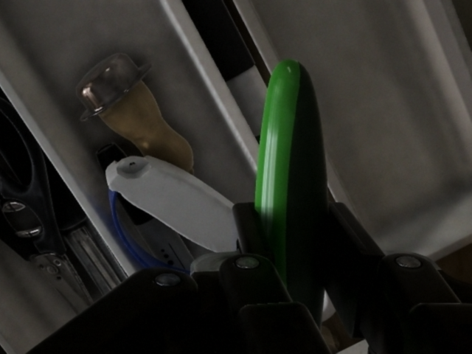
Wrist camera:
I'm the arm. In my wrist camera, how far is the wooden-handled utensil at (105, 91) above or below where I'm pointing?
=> Up: 1.2 centimeters
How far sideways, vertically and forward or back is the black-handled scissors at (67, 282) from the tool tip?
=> Left: 10.0 centimeters, down: 11.5 centimeters and forward: 18.4 centimeters
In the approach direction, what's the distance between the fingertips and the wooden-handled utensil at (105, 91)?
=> 16.2 centimeters
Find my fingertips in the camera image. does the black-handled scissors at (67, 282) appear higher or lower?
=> Lower
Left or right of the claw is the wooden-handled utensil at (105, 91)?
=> Left
